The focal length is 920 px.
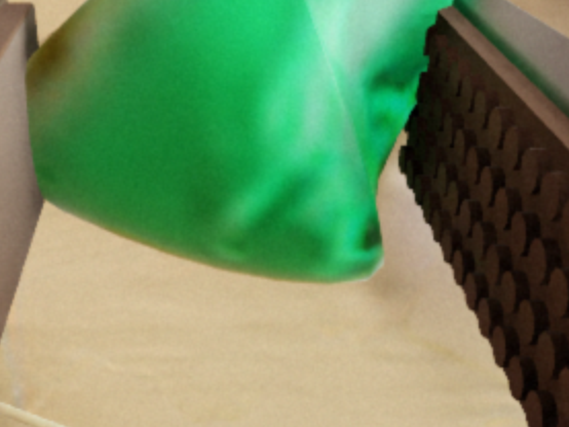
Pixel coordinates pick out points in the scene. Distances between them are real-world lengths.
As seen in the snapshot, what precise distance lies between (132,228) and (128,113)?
0.013 meters

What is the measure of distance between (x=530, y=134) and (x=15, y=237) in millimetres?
44

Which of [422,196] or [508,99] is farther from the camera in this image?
[422,196]

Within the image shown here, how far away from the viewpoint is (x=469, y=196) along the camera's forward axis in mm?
81

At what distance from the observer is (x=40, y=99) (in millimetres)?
86

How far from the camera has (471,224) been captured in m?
0.077

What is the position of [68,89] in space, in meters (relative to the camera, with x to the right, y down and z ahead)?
(-0.020, -0.012, 0.085)

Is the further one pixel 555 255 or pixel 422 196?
pixel 422 196

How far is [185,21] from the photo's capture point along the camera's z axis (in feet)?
0.272

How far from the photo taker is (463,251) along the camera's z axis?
0.264 feet

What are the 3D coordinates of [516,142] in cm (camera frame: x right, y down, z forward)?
(1.6, -0.5, 6.6)

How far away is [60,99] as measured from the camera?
0.280 feet

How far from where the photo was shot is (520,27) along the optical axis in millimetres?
82

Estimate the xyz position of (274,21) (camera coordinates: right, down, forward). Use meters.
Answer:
(-0.001, -0.017, 0.082)

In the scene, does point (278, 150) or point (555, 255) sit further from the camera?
point (278, 150)

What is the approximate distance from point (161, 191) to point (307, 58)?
1.8 centimetres

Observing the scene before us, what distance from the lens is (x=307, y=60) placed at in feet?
0.270

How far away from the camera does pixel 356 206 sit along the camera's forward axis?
0.086 meters
